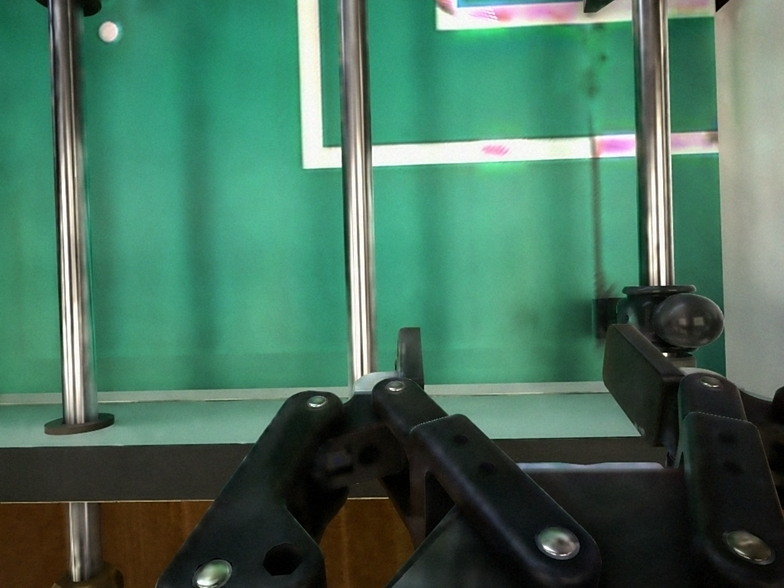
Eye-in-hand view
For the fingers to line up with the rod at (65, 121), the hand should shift eight inches left.
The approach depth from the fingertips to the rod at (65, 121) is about four inches.
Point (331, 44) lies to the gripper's left.
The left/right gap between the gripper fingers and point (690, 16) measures six inches right.
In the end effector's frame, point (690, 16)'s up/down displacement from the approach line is five inches up.
